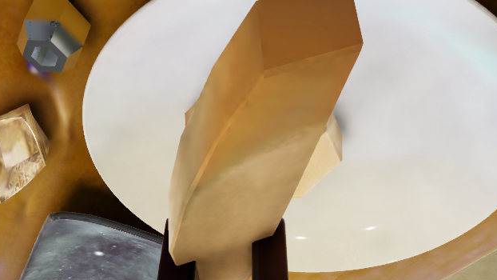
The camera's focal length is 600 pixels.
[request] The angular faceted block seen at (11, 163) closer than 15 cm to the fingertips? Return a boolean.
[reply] False
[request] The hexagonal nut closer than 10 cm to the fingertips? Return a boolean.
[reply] False
